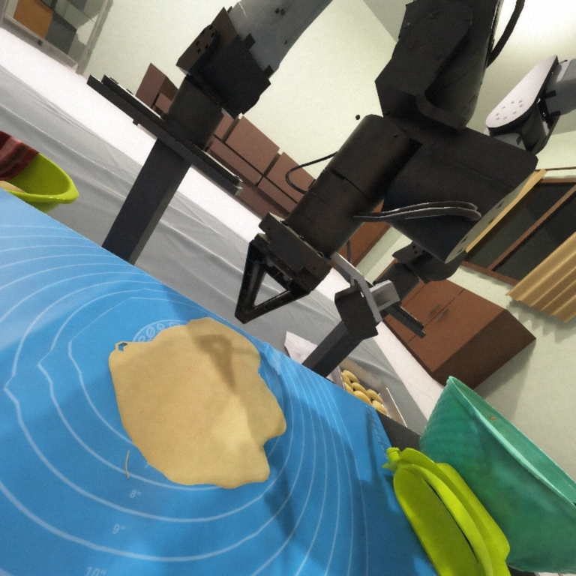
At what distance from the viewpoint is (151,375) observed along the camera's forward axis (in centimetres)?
16.2

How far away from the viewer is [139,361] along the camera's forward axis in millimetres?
165

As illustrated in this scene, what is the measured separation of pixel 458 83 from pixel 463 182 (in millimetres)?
73

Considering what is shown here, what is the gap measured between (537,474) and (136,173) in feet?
4.979

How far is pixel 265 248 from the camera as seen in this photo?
7.96 inches

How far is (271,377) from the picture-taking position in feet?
0.813

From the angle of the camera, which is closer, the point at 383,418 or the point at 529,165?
the point at 529,165

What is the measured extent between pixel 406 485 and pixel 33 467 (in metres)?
0.282

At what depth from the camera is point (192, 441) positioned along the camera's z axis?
145 mm

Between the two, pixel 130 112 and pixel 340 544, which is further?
pixel 130 112

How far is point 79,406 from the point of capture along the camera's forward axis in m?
0.124

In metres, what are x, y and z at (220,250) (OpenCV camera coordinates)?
(-0.300, -0.166, 1.083)

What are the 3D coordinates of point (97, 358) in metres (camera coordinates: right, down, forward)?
(-0.118, 0.044, 0.150)

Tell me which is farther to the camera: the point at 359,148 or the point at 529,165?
the point at 359,148

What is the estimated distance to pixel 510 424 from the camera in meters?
0.342

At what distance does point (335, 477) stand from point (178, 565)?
0.438ft

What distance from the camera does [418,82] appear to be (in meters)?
0.156

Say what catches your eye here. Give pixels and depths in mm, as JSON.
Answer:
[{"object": "flattened dough sheet", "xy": [186, 412], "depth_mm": 157}, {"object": "yellow-green plastic pastry mold", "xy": [449, 544], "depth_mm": 209}]
